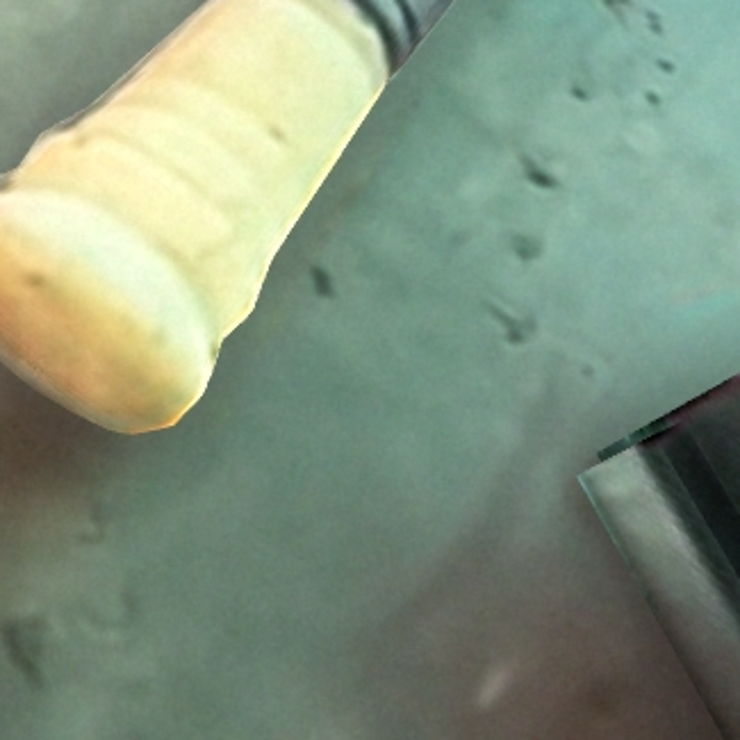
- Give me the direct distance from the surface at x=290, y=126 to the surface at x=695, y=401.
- 0.055 m
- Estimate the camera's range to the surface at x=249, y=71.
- 0.128 m
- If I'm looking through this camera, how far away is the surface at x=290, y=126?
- 0.130 m
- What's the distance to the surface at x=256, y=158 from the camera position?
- 0.126 m
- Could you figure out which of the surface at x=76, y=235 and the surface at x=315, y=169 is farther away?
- The surface at x=315, y=169
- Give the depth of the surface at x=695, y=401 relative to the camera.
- 0.133 m
